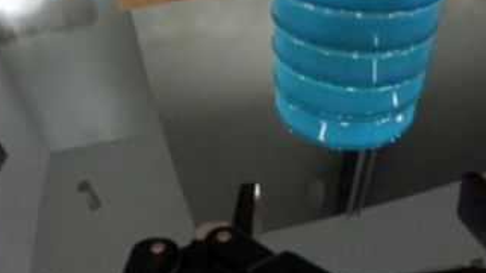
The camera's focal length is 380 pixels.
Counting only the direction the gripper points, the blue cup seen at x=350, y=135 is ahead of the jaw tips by 0.6 centimeters.
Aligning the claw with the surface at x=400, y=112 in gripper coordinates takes 1.9 centimeters right and 3.1 centimeters up.
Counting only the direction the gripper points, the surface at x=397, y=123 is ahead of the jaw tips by 1.0 centimeters.
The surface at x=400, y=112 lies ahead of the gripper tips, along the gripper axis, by 0.6 centimeters.
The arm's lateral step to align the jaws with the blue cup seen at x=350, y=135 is 0.3 centimeters left.
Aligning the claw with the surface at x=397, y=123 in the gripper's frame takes 1.9 centimeters right and 2.5 centimeters up.
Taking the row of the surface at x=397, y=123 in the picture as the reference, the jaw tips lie below it.
